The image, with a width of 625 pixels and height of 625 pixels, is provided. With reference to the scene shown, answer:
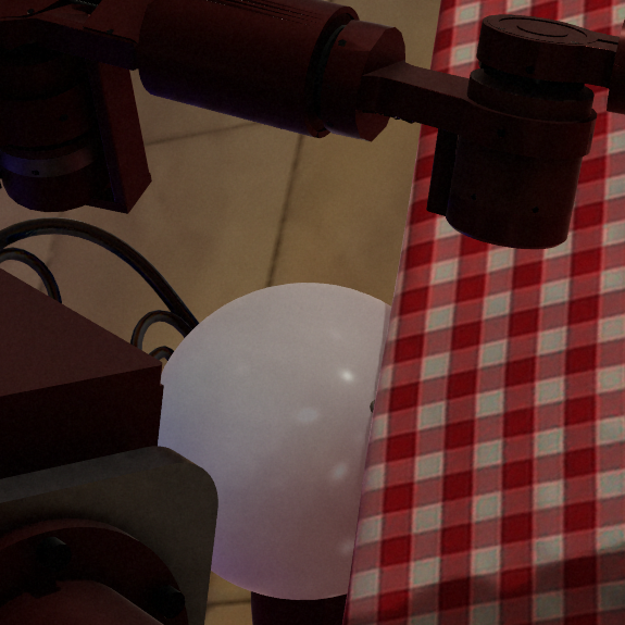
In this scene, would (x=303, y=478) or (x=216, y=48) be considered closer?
(x=216, y=48)

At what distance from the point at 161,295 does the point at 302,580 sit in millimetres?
262

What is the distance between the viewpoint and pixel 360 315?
1.523 m

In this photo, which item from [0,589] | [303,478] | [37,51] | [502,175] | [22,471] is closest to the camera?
[0,589]

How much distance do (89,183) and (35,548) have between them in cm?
56.8

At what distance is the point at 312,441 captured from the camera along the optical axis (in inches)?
58.03

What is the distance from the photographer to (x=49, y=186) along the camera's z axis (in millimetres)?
1326

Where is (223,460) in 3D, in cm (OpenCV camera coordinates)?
(-5.4, 9.0, 149.6)

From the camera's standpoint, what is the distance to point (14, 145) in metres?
1.299

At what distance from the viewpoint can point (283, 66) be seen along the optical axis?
1181 millimetres

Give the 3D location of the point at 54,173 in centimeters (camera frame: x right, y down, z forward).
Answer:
(-13.8, -7.5, 131.7)

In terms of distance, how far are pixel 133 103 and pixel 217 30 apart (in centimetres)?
12.8

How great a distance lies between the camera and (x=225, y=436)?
4.902 ft

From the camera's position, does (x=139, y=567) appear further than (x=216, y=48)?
No

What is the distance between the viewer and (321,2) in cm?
119.8

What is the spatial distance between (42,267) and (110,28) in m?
0.394

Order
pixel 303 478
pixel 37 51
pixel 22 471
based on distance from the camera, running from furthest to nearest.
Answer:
pixel 303 478, pixel 37 51, pixel 22 471

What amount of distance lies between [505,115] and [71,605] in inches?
17.19

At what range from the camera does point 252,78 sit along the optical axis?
1189mm

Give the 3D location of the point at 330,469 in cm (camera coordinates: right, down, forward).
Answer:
(1.1, 9.4, 147.6)

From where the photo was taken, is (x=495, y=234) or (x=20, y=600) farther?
(x=495, y=234)

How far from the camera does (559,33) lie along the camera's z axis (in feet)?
3.781

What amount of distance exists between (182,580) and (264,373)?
0.649 m
